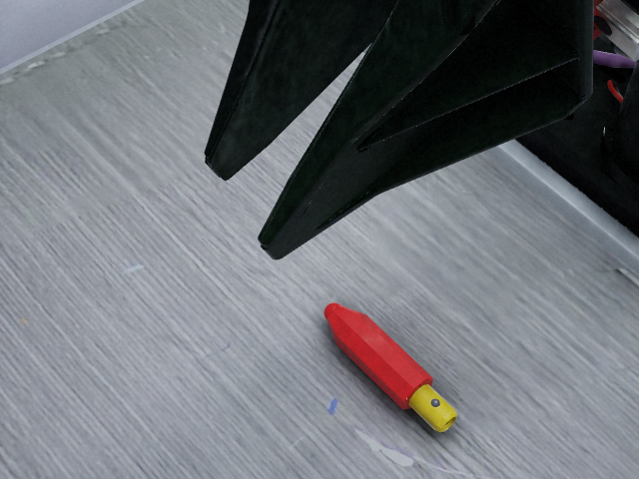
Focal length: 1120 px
Q: Is the red tapered cylinder @ (x=385, y=352)'s width bigger than 32 mm?
A: no
Q: What would the red tapered cylinder @ (x=385, y=352) measure tip to tip? Reply in plain English.
A: A ruler laid along the red tapered cylinder @ (x=385, y=352) would read about 75 mm.
